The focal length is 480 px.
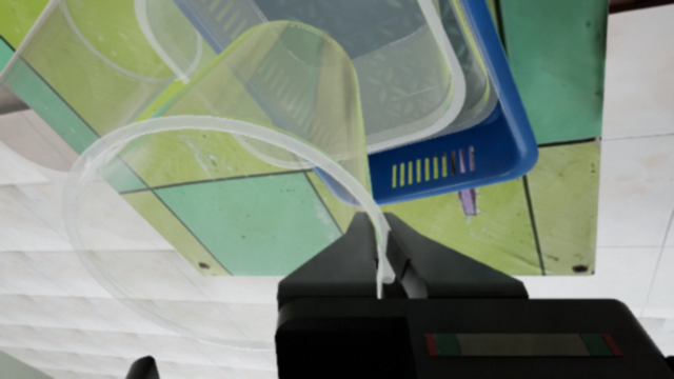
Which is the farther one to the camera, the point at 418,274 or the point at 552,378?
the point at 418,274

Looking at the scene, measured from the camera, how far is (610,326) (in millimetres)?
88

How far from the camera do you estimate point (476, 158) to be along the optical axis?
355mm

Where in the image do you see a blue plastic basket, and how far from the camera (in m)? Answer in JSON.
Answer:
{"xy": [498, 159], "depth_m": 0.344}

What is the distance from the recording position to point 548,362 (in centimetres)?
8.1

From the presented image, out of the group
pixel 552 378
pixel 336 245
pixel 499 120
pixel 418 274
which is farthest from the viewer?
pixel 499 120

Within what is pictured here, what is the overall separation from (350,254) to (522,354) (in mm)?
48

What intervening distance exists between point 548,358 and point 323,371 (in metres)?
0.043

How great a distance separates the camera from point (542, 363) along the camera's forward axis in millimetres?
81

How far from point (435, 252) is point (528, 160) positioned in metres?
0.231

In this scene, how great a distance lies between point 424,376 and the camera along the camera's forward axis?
0.258 ft

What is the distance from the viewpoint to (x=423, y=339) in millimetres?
85

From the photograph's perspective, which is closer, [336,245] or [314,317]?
[314,317]

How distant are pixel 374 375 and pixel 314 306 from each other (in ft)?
0.067

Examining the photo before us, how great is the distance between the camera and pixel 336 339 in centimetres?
9.3

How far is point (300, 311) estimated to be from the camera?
92 mm

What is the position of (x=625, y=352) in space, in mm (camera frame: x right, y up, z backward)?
(50, -28, -83)

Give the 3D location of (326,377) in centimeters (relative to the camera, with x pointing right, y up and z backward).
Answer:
(-0.2, -3.9, -9.9)
